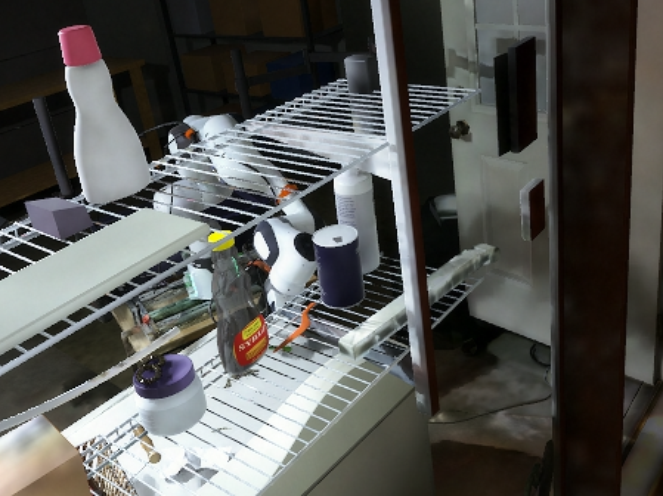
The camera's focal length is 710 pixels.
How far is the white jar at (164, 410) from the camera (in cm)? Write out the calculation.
True size ≈ 9.9 cm
Edge pixels: (140, 419), (204, 397)
Size in pixels = √((204 - 140)² + (419 - 397)²) = 68 px
Distance from the camera = focal length · true size / size in pixels = 710 · 9.9 / 68 = 103.4 cm
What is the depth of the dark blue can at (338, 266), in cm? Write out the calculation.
True size ≈ 15.9 cm
Edge pixels: (334, 224), (343, 308)
Size in pixels = √((343 - 334)² + (308 - 224)²) = 84 px
Distance from the camera = focal length · true size / size in pixels = 710 · 15.9 / 84 = 134.4 cm
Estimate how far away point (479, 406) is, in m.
2.81
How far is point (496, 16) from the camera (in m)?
2.40
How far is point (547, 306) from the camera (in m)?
2.74
